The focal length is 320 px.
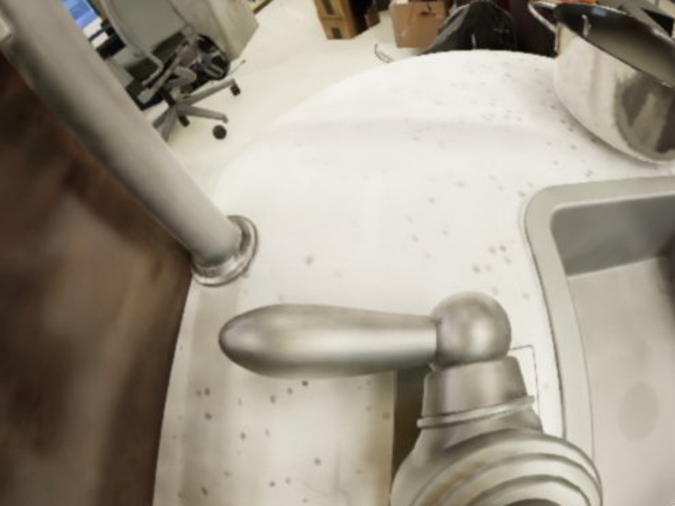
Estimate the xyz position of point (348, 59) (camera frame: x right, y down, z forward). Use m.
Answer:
(0.076, -0.978, 1.398)

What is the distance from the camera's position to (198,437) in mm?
118

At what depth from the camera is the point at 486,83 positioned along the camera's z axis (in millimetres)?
194

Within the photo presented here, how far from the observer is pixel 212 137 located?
1.312 meters

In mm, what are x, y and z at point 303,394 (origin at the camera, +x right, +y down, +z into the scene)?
(-13, 58, 121)

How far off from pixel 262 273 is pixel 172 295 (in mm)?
50

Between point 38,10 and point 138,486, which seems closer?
point 38,10

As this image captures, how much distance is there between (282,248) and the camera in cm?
16.1

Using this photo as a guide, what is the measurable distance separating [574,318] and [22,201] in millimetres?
213

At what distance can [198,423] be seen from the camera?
0.121 metres

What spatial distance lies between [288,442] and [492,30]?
992mm

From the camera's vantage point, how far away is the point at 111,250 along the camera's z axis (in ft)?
0.360

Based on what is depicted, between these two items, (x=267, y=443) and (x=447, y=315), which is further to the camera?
(x=267, y=443)

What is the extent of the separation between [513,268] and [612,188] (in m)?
0.085

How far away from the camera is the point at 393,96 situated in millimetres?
208

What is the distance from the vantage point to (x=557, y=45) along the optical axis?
0.143 metres

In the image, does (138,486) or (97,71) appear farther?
(138,486)

